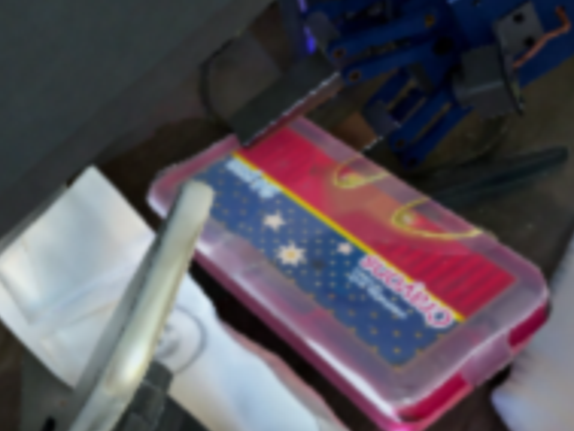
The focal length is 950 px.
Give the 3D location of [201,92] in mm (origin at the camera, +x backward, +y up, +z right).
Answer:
(-585, 76, -52)

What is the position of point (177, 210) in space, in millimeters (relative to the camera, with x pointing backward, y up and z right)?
(-267, 1, -31)

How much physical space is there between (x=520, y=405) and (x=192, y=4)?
0.681 feet

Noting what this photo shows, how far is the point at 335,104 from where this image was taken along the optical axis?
1.908ft

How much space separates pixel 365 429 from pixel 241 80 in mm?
258

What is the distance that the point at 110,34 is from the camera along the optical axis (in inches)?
12.39

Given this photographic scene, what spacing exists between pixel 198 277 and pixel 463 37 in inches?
6.57

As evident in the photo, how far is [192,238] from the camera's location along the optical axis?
0.856 ft

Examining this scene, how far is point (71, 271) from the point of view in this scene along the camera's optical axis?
410 mm

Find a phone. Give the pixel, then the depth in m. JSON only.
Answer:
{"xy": [119, 377], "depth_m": 0.231}

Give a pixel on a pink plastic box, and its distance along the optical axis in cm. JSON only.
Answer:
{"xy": [447, 302], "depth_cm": 40.0}

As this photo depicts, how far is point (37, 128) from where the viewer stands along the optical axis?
0.30 meters

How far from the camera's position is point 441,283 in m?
0.41

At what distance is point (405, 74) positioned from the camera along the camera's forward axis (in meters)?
0.51

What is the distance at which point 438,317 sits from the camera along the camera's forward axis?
0.40m
